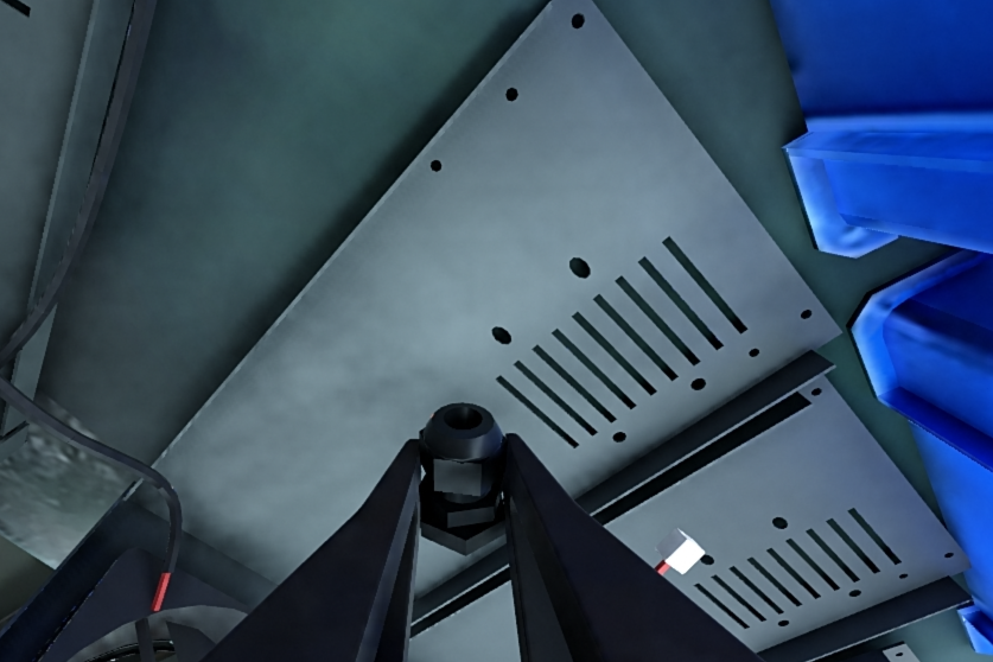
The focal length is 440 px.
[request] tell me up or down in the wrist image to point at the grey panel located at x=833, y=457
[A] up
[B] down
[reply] B
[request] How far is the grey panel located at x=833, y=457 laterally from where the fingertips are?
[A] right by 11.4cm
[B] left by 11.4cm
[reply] A
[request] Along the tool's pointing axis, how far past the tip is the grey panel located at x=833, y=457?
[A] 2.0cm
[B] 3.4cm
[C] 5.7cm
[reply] A
